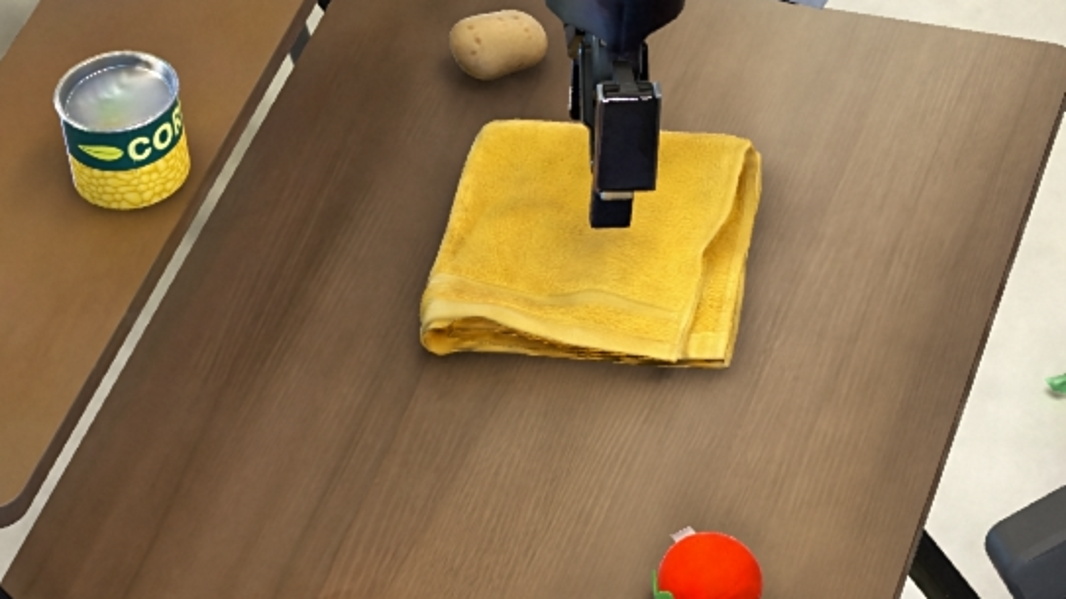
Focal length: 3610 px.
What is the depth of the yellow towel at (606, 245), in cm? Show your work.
Real span ≈ 16.9 cm
Edges: (443, 234), (747, 256)
Span in the image = sqrt((747 - 443)^2 + (256 - 234)^2) = 305 px
Distance = focal length * real span / span in the image = 3610 * 16.9 / 305 = 200.0 cm
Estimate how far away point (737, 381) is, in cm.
194.9
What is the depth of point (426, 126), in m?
2.126
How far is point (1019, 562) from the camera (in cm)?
140.0
